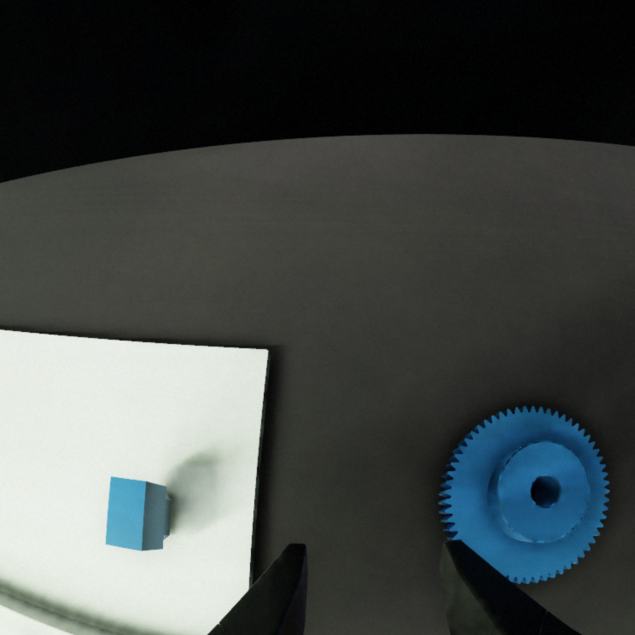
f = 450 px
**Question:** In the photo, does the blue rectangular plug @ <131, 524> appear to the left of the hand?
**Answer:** yes

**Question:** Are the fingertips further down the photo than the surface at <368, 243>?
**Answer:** yes

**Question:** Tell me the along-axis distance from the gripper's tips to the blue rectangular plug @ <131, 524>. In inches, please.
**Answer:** 0.4 inches

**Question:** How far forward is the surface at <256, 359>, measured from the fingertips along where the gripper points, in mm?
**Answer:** 69 millimetres

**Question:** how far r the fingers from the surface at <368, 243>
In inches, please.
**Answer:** 5.0 inches

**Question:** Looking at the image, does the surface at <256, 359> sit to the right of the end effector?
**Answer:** no

